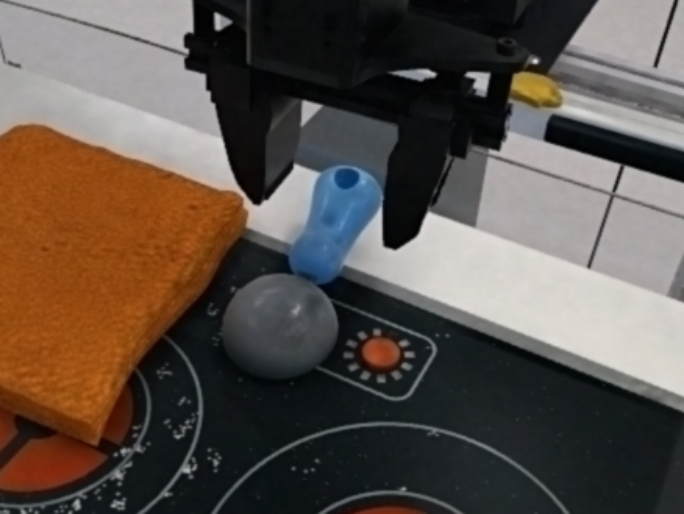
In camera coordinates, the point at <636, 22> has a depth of one hundred eighty-nine centimetres.
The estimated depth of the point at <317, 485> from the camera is twenty-five centimetres.
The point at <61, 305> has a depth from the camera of twenty-eight centimetres.
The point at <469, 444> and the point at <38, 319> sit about thirteen centimetres from each other.
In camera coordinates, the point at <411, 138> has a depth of twenty-six centimetres.
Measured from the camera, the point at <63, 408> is twenty-six centimetres away.
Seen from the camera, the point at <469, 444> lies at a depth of twenty-six centimetres.
